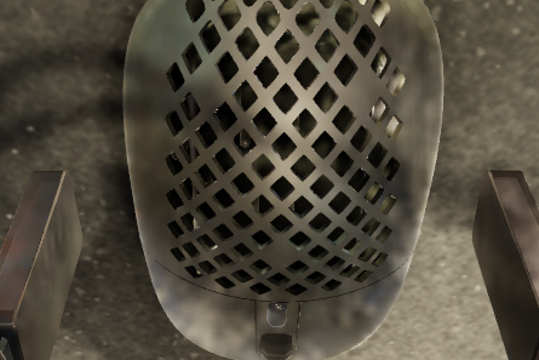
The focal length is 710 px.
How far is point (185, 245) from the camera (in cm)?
14.7
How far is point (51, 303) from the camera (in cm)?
13.4
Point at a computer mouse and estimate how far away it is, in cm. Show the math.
Position in the image: (254, 258)
Opposite edges: (126, 151), (437, 151)
Size in pixels = 437 - 126 = 311 px
Actual size ≈ 6.3 cm
Distance = focal length * actual size / size in pixels = 710 * 6.3 / 311 = 14.4 cm
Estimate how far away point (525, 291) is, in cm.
12.2
